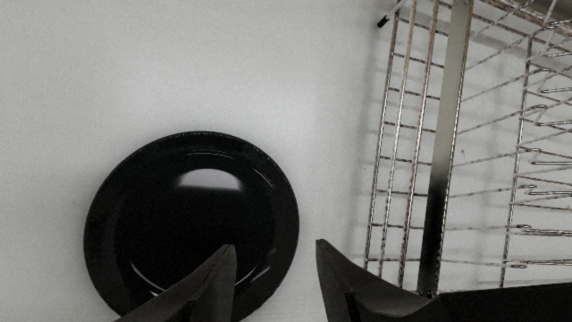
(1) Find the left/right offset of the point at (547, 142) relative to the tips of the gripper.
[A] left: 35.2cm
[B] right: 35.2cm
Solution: [B] right: 35.2cm
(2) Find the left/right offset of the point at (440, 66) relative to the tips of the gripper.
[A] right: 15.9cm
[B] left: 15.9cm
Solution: [A] right: 15.9cm
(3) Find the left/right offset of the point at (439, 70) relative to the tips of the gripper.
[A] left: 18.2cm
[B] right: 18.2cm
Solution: [B] right: 18.2cm
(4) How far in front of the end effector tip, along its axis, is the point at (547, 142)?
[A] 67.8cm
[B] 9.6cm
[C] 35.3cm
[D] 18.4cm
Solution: [D] 18.4cm
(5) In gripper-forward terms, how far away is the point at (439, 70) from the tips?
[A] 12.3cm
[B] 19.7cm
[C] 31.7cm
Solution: [B] 19.7cm
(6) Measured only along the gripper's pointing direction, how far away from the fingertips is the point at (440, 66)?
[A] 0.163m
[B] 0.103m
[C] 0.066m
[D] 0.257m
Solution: [A] 0.163m
